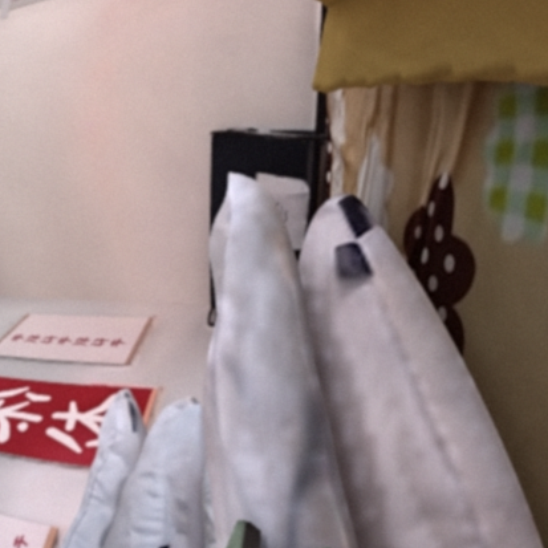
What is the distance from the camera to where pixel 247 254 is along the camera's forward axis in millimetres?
314

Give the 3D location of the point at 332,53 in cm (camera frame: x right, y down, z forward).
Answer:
(7.4, -27.9, 40.7)

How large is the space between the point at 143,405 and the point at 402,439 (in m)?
1.55

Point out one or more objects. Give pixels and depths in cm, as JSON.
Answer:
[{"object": "white pillow", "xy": [266, 344], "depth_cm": 23.9}]

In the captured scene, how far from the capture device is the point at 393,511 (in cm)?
17.3

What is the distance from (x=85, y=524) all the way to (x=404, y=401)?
0.69 meters

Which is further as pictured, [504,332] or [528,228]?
[504,332]

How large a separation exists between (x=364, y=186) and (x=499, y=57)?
14.37 inches

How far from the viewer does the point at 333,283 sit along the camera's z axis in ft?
0.97

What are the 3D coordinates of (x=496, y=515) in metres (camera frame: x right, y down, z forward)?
(0.115, 0.123, 0.136)

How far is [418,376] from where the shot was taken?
210 mm

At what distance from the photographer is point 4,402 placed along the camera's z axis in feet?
4.42

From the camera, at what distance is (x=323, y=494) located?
152mm

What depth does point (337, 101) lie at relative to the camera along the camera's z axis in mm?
643

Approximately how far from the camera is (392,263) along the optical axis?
0.28m

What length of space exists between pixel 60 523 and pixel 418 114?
1.42m

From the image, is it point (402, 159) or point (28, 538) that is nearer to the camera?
point (402, 159)

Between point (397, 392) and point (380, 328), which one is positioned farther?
point (380, 328)
